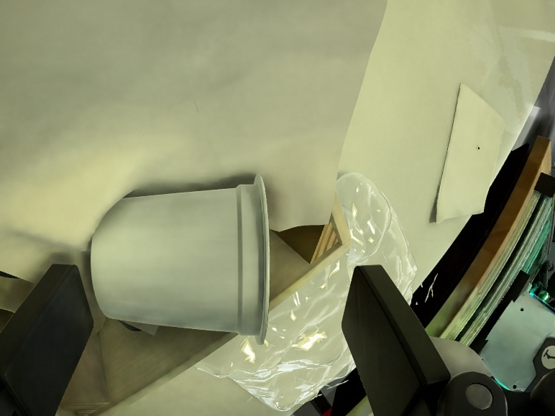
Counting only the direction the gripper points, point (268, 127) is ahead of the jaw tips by 14mm.
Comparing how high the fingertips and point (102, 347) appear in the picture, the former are higher.
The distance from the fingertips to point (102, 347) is 84mm.
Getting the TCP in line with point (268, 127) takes 14mm to the right and 38mm up.
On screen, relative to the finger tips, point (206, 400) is lower.
